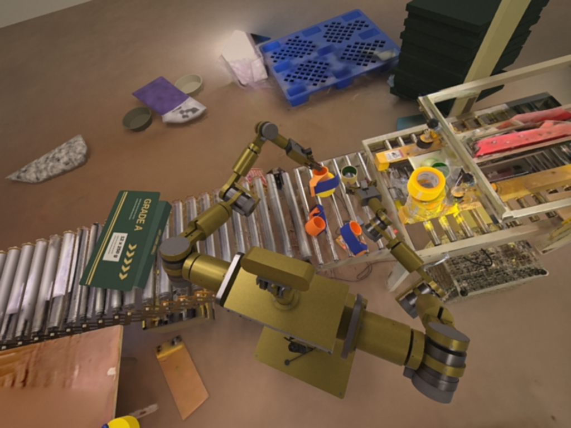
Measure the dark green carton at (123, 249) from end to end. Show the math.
Physical span: about 50.7 cm
Endpoints: (110, 289), (143, 191)
Span in pixels = sqrt((143 - 110)^2 + (289 - 191)^2) = 103 px
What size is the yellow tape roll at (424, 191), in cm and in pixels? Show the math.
Physical span: about 13.1 cm
Endpoints: (418, 199), (433, 168)
Span in pixels = sqrt((433 - 418)^2 + (199 - 168)^2) = 34 px
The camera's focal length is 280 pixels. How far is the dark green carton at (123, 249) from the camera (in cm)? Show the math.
Distance = focal length * physical span / span in pixels = 280 * 50.7 / 103 = 137.8 cm
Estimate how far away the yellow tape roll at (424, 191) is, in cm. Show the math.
Distance = focal length * physical span / span in pixels = 280 * 13.1 / 34 = 107.9 cm
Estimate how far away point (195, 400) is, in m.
1.682
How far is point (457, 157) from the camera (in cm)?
116.1
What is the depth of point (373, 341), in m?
0.686
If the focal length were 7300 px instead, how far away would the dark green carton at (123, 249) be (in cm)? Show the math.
Distance = focal length * physical span / span in pixels = 7300 * 50.7 / 103 = 3593.3 cm
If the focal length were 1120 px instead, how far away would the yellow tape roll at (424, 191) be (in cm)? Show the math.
Distance = focal length * physical span / span in pixels = 1120 * 13.1 / 34 = 431.5 cm
